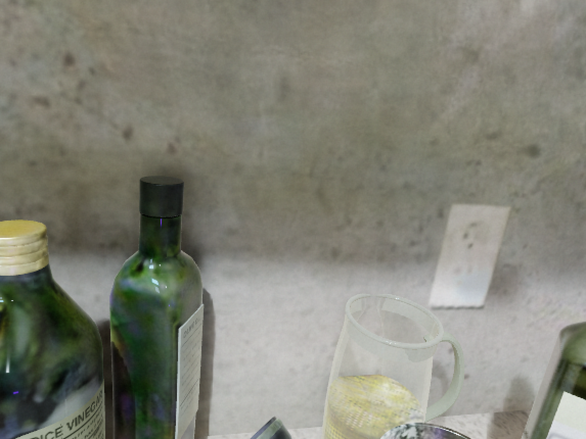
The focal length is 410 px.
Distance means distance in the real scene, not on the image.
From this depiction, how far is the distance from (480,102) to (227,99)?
9.00 inches

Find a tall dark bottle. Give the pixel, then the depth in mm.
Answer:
(140,380), 313 mm

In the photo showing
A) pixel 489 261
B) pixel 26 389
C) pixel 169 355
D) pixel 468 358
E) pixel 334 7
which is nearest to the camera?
pixel 26 389

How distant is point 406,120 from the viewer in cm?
36.5

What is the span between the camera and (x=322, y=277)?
0.393 meters

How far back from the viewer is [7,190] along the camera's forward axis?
1.020 ft

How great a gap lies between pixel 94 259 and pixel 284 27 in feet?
0.800

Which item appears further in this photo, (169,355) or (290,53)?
(290,53)

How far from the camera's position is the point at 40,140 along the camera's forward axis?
1.004ft

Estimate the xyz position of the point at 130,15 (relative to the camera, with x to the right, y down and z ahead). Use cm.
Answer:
(-11.7, -14.6, 29.5)

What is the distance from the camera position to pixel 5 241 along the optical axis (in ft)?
0.711

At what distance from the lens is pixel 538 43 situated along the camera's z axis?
371mm

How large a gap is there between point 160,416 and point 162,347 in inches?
2.47

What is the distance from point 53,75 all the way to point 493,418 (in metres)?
0.574

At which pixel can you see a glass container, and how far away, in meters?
(392, 397), 0.342 meters

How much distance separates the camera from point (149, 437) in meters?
0.326

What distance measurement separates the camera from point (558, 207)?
43.0 centimetres

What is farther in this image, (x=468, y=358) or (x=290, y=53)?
(x=468, y=358)

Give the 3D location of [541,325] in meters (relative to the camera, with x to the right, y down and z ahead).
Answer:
(0.290, 0.124, 0.475)
